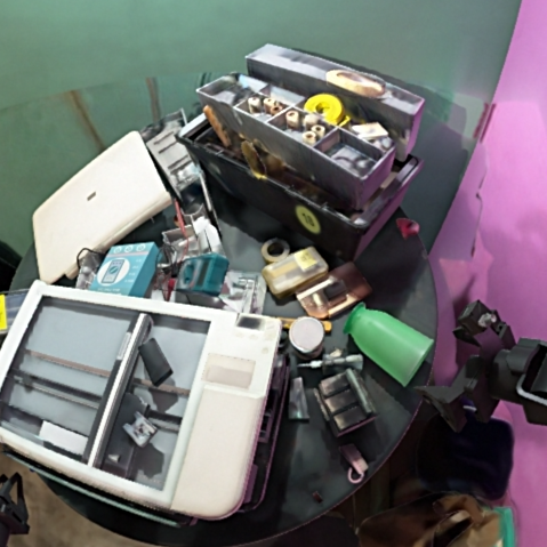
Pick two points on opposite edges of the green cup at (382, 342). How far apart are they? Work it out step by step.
True size ≈ 7.0 cm
Opposite edges: (372, 358), (398, 319)
Apparent size = √((398 − 372)² + (358 − 319)²) = 47 px
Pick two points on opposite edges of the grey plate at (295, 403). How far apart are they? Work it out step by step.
True size ≈ 6.4 cm
Opposite edges: (298, 377), (298, 418)
Apparent size = 418 − 377 = 41 px
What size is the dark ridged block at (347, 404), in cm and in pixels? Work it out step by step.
True size ≈ 7.6 cm
Opposite edges: (333, 376), (358, 426)
Apparent size = √((358 − 333)² + (426 − 376)²) = 56 px
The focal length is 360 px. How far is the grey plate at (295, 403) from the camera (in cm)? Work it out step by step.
Distance from the camera = focal length × true size ÷ apparent size = 360 × 6.4 ÷ 41 = 56.2 cm
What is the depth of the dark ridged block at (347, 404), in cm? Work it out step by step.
Distance from the camera = focal length × true size ÷ apparent size = 360 × 7.6 ÷ 56 = 48.9 cm
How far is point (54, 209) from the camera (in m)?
0.764
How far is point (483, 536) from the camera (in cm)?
64.7
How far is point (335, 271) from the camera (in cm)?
62.6
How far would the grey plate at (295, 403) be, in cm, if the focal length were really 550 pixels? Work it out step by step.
Distance from the camera = focal length × true size ÷ apparent size = 550 × 6.4 ÷ 41 = 85.9 cm
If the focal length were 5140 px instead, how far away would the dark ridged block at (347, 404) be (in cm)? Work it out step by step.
Distance from the camera = focal length × true size ÷ apparent size = 5140 × 7.6 ÷ 56 = 697.6 cm
